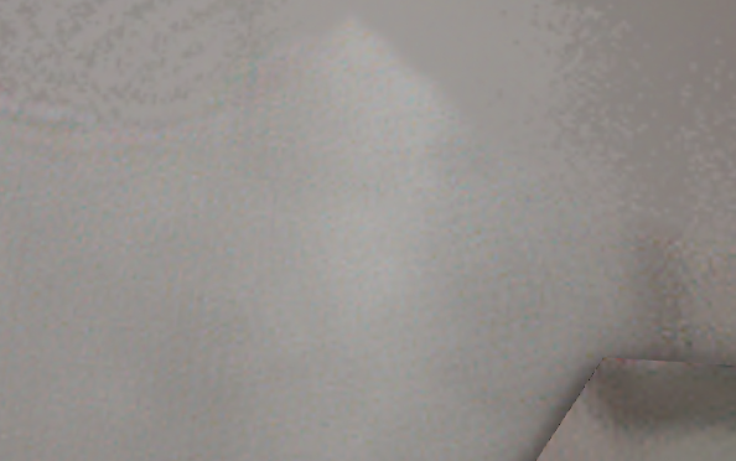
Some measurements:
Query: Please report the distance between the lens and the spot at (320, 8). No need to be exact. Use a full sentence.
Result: Along the camera's viewing axis, the spot at (320, 8) is 22 cm out.
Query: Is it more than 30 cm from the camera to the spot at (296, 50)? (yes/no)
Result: No
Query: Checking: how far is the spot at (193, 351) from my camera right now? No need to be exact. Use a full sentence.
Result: In this image, the depth of the spot at (193, 351) is roughly 21 cm.
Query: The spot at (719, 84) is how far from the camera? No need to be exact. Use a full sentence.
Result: The spot at (719, 84) has a depth from the camera of 21 cm.
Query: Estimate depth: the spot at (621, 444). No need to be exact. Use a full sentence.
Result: The image puts the spot at (621, 444) at a depth of 20 cm.
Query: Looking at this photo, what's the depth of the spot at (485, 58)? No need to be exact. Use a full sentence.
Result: Looking through the camera, the spot at (485, 58) is about 22 cm away.
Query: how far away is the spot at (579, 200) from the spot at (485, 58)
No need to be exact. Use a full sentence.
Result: The straight-line distance between the spot at (485, 58) and the spot at (579, 200) is 4 cm.
